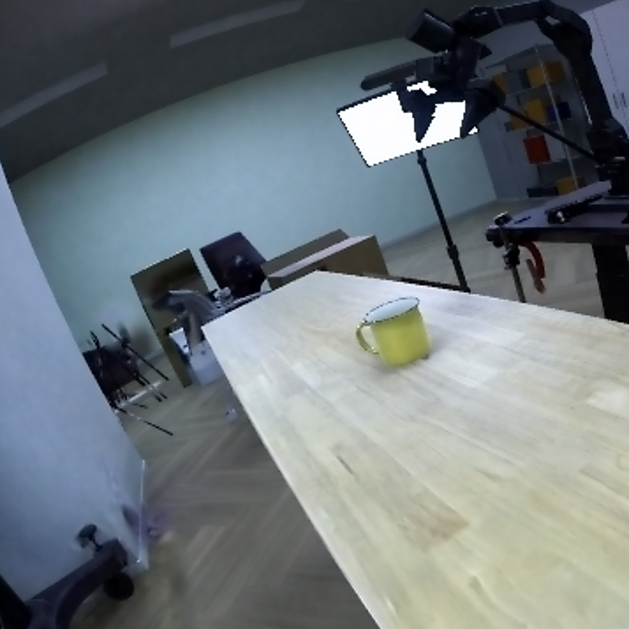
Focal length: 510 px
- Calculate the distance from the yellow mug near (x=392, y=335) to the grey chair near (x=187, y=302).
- 1.93 meters.
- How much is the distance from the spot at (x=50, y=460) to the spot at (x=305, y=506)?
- 1.48 meters.
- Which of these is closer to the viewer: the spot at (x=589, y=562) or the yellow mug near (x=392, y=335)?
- The spot at (x=589, y=562).
